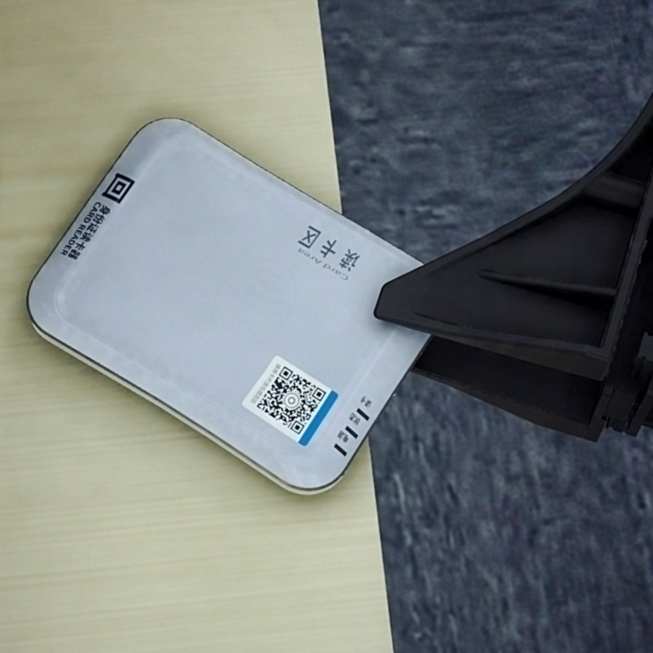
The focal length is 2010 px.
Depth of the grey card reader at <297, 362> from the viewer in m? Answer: 0.66 m
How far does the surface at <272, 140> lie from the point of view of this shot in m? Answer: 0.72 m
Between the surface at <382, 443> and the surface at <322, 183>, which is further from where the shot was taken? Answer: the surface at <382, 443>
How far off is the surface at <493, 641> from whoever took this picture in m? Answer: 1.40 m
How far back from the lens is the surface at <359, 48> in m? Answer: 1.53 m
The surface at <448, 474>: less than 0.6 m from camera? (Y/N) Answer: N
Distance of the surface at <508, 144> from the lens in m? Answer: 1.51 m
